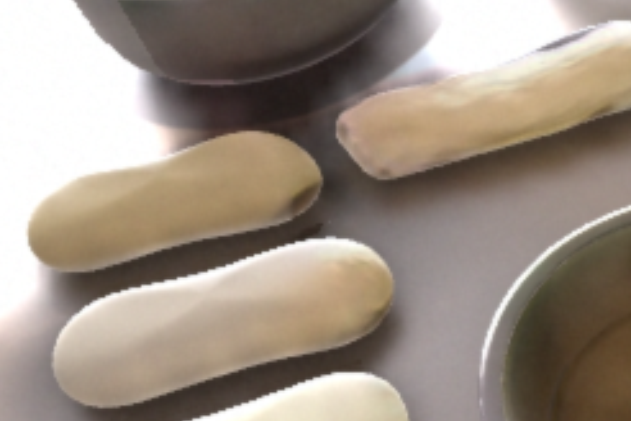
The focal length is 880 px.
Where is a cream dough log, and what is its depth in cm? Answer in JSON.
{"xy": [178, 327], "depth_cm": 34.5}
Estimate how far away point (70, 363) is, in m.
0.35
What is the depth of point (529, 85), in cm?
39.9
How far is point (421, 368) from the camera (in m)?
0.34
